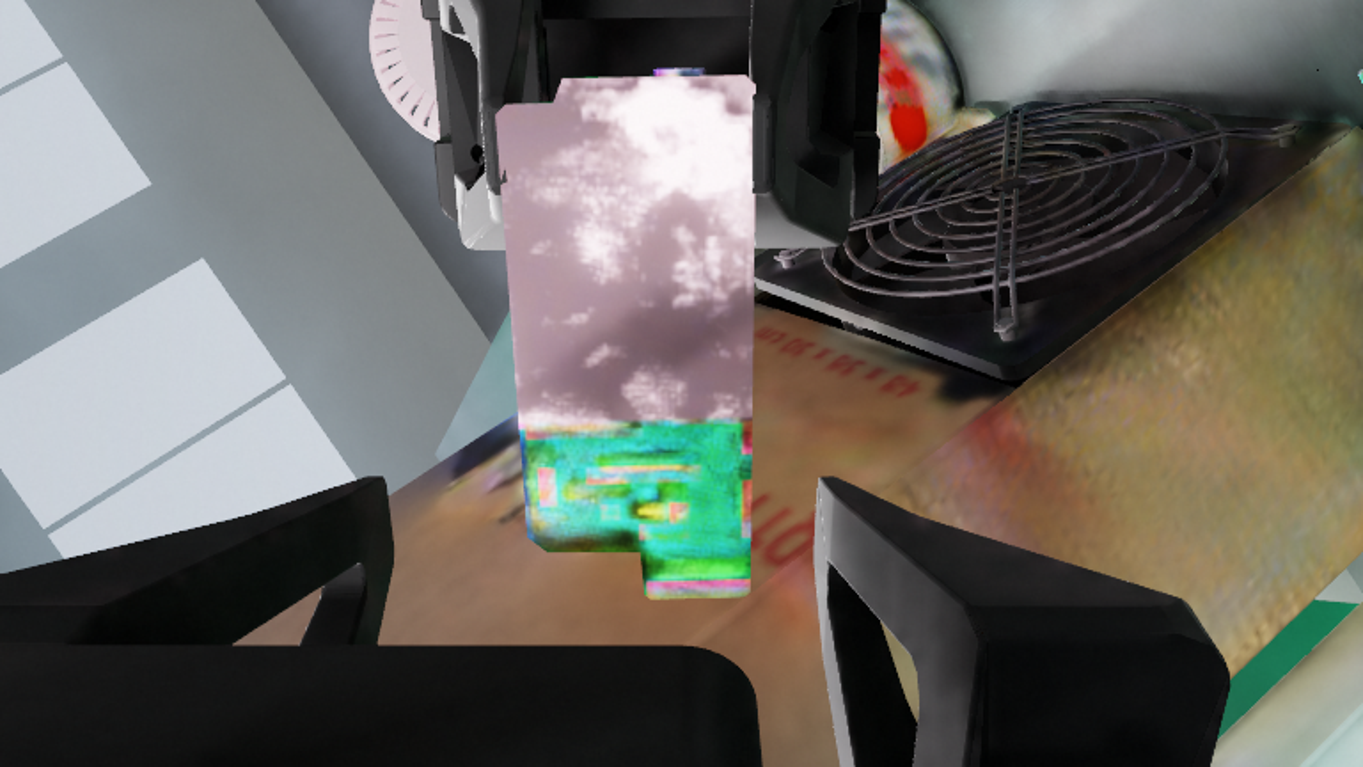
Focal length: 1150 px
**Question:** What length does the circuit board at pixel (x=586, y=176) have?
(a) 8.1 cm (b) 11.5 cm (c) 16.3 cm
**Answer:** (a) 8.1 cm

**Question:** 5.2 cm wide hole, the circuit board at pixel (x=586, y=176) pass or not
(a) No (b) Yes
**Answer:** (b) Yes

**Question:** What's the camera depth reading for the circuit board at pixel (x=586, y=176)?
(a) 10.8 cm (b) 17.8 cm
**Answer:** (b) 17.8 cm

